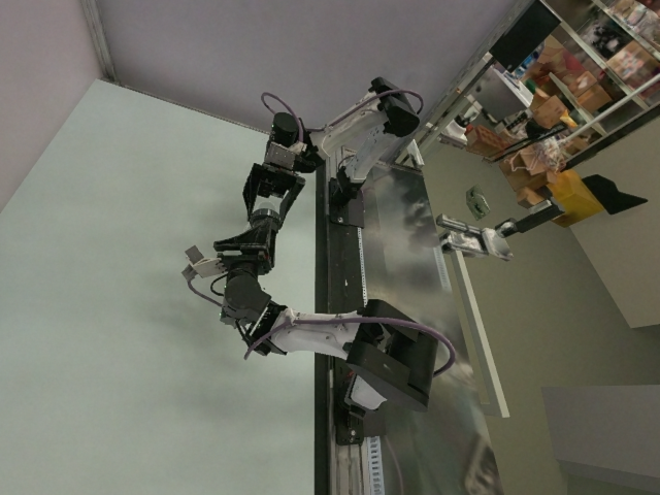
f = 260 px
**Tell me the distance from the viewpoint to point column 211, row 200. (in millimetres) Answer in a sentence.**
Point column 211, row 200 sits 759 mm from the camera.

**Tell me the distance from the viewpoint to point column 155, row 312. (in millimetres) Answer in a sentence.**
Point column 155, row 312 sits 581 mm from the camera.

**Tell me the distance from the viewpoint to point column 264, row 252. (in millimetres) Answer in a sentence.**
Point column 264, row 252 sits 499 mm from the camera.

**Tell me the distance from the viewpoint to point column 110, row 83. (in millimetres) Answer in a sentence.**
Point column 110, row 83 sits 834 mm from the camera.

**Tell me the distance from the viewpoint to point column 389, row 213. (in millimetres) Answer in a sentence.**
Point column 389, row 213 sits 1044 mm from the camera.

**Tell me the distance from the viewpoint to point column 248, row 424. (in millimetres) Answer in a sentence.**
Point column 248, row 424 sits 558 mm from the camera.

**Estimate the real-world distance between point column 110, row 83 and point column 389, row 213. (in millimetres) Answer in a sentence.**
The distance separating point column 110, row 83 and point column 389, row 213 is roughly 1031 mm.

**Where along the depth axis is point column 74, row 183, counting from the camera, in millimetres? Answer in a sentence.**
In this image, the depth of point column 74, row 183 is roughly 634 mm.

